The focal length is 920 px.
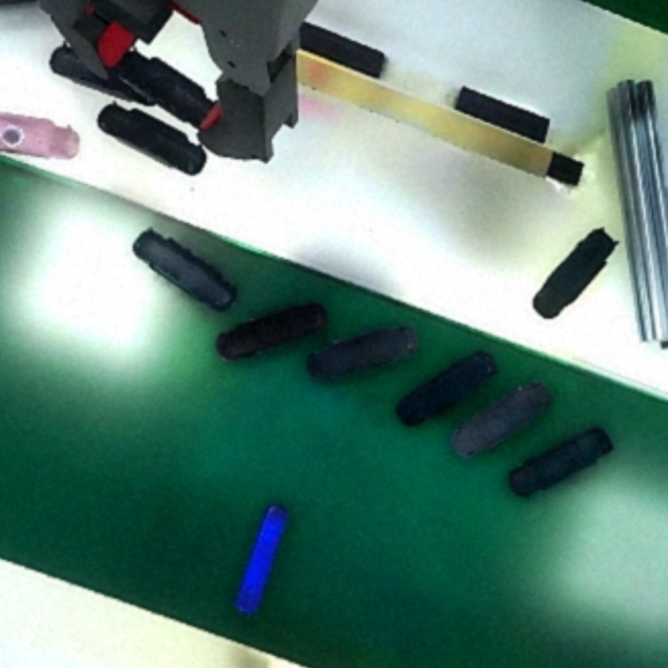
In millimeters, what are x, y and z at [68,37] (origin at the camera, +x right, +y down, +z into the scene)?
(-191, -211, 667)

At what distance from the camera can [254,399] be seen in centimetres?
70.6

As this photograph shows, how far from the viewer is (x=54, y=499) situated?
26.27 inches

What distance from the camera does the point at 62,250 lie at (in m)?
0.708

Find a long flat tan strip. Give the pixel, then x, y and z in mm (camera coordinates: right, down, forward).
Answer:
(462,133), at (105, -163, 774)

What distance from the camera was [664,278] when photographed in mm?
747

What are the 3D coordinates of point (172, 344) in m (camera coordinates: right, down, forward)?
(-0.125, 0.008, 0.705)

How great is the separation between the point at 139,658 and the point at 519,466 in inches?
12.71

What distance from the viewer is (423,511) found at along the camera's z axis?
707 millimetres

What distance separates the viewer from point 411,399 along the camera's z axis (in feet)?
2.367

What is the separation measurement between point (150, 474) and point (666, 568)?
412 millimetres

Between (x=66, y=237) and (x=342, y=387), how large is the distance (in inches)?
9.58

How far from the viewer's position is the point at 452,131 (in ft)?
2.537

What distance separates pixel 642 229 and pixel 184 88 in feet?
1.233

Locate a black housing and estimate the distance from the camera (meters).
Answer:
(164, 82), 0.705 meters

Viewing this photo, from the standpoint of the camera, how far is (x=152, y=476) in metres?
0.682
